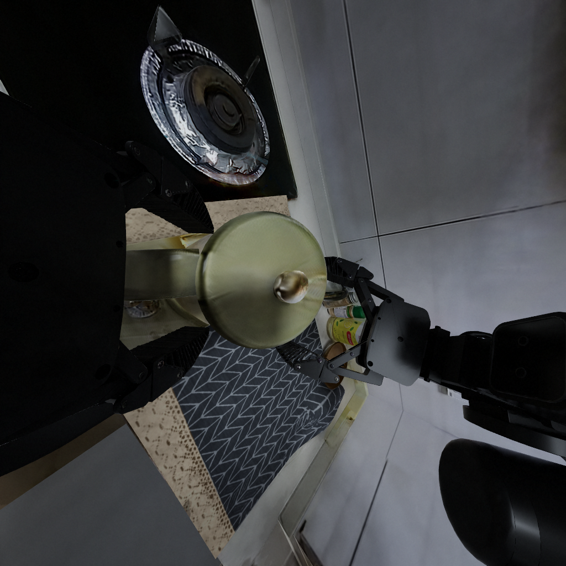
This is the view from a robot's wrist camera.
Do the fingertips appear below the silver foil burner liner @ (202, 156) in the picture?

yes

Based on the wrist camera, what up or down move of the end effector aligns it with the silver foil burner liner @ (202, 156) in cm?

up 21.9 centimeters

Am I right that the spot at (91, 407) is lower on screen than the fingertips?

yes

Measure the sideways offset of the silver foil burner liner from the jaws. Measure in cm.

left 6.5 centimeters

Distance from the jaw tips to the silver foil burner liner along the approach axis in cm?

about 11.0 centimeters

